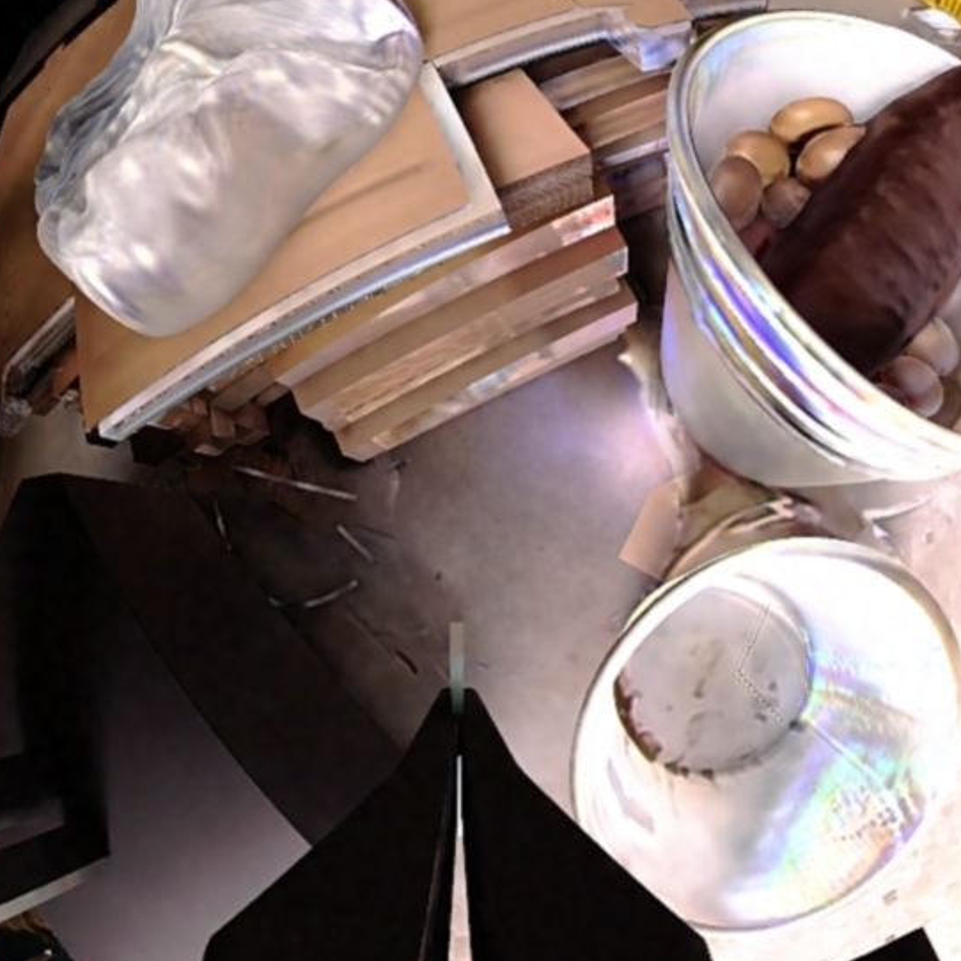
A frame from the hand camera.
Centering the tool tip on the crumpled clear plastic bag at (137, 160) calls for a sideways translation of 16.4 cm left.
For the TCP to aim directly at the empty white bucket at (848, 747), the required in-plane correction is 33.6 cm right and 24.9 cm down.
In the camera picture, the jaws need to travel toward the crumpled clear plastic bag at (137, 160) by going up.
